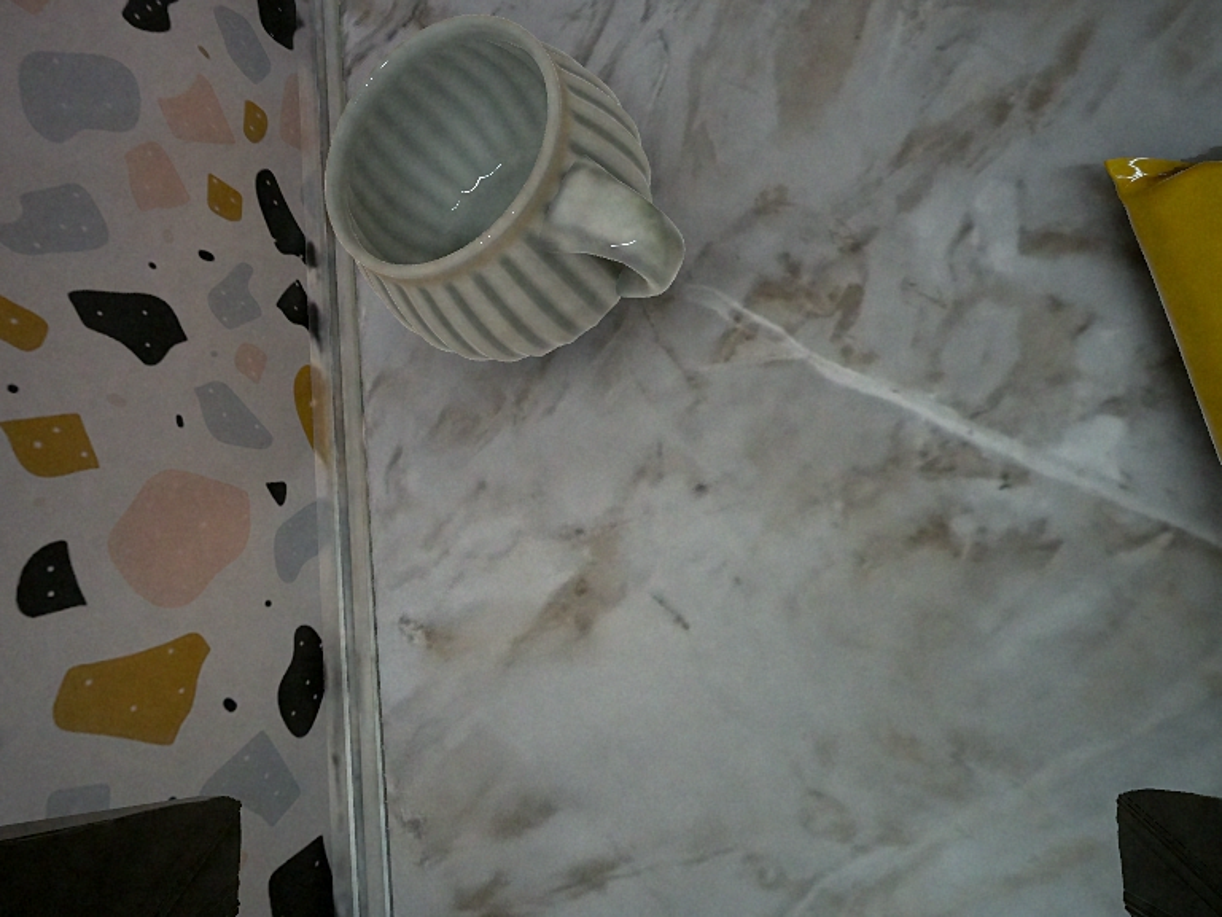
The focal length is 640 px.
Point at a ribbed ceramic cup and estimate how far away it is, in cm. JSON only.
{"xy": [427, 153], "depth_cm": 25.2}
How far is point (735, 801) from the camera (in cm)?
19.8
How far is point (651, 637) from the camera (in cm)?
21.7
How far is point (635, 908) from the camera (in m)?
0.204
